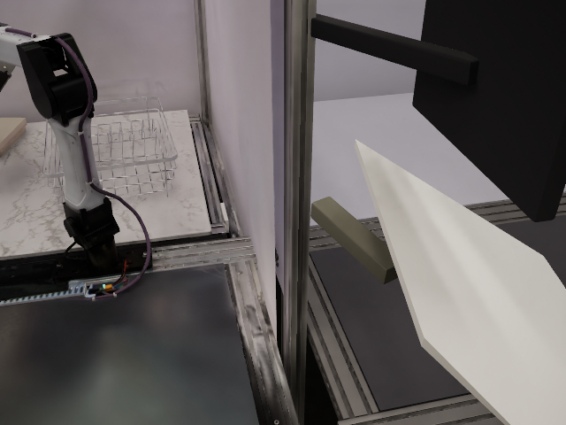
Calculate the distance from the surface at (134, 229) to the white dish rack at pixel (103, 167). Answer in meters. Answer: Roughly 0.16 m in a straight line.
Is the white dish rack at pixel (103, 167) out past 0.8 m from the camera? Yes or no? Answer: yes
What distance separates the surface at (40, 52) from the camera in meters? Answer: 0.95 m.
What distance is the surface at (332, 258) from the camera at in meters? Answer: I'd estimate 1.23 m.
